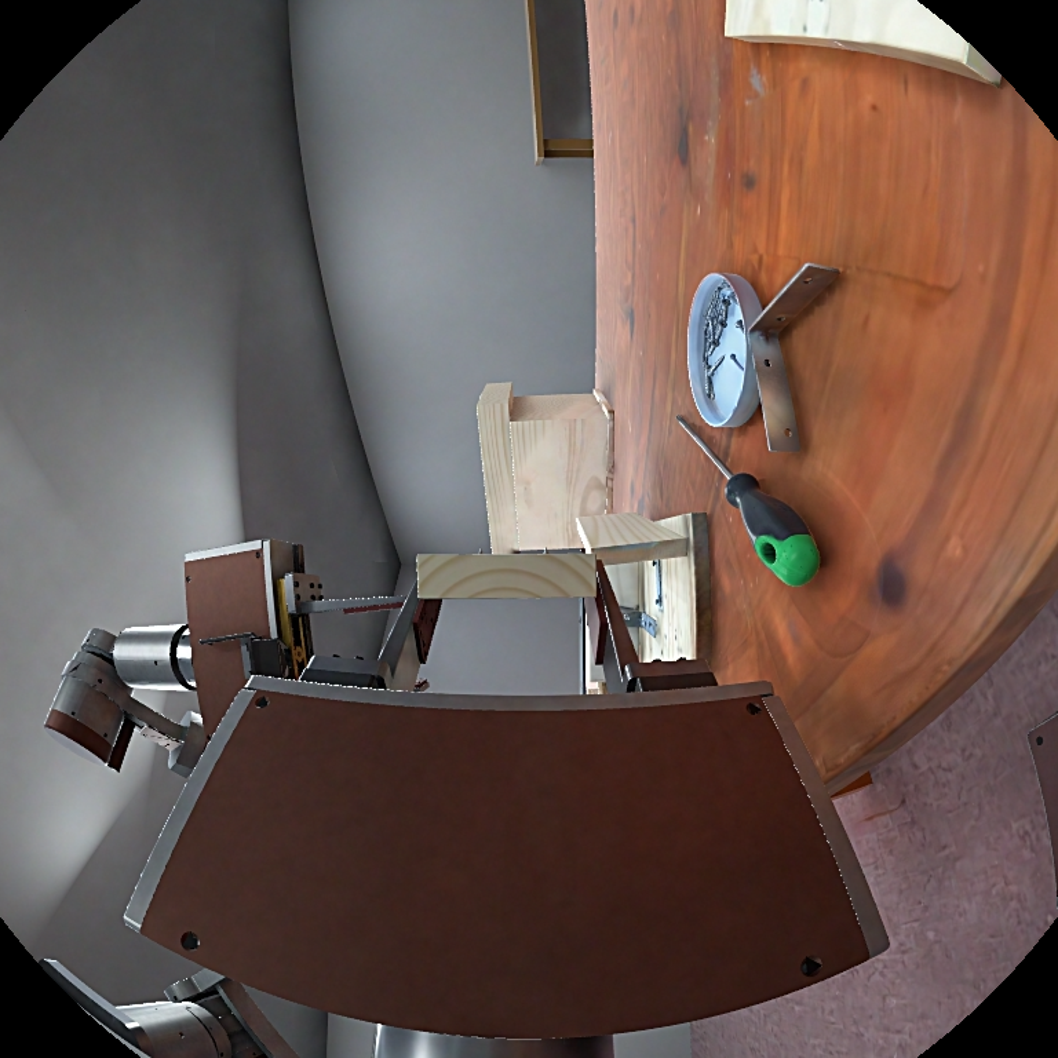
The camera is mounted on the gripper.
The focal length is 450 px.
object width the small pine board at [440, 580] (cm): 1.6
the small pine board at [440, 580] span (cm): 6.2
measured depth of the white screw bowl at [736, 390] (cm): 24.5
